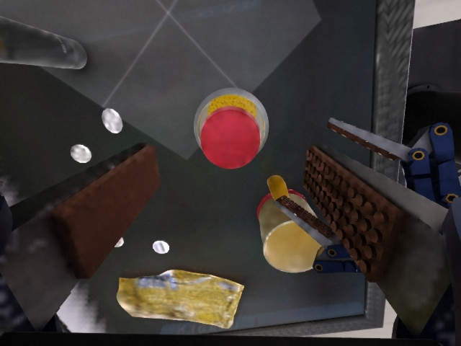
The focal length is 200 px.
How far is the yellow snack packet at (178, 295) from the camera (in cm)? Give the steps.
True size ≈ 24.9 cm
Edge pixels: (118, 288), (238, 303)
Apparent size = √((238 − 118)² + (303 − 288)²) = 121 px
Depth = focal length × true size / apparent size = 200 × 24.9 / 121 = 41.2 cm
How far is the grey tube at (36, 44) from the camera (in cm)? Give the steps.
True size ≈ 3.7 cm
Edge pixels: (34, 65), (38, 28)
Apparent size = √((38 − 34)² + (65 − 28)²) = 37 px
Depth = focal length × true size / apparent size = 200 × 3.7 / 37 = 20.0 cm
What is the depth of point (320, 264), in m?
0.172
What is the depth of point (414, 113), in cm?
54.0
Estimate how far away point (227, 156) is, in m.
0.128
